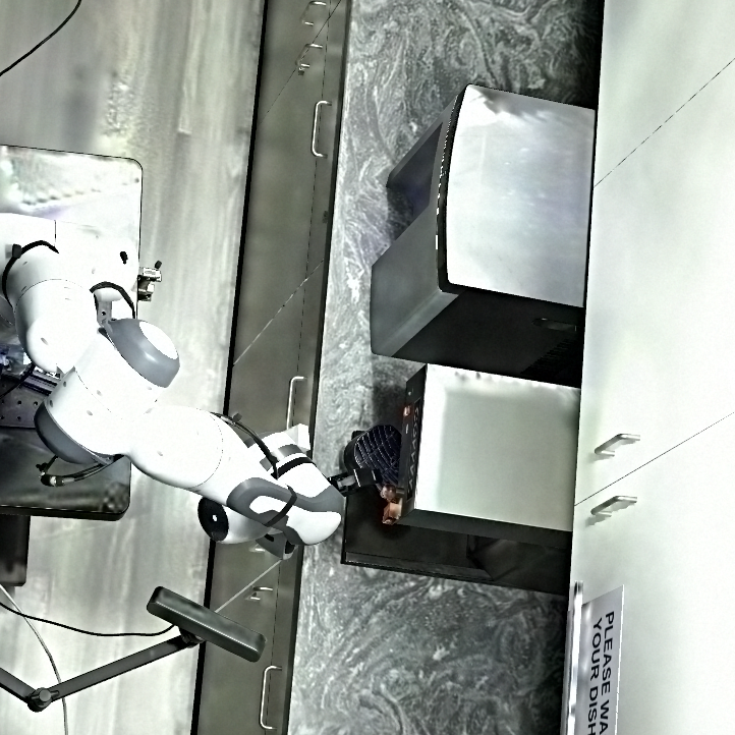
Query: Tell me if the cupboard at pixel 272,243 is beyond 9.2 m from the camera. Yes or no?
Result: No.
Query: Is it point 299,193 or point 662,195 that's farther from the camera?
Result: Point 299,193.
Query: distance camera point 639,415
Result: 3.30 m.
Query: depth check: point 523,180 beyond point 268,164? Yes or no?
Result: No.
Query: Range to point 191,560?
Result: 4.65 m.
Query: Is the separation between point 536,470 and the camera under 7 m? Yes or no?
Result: Yes.
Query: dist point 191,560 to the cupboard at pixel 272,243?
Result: 0.62 m.
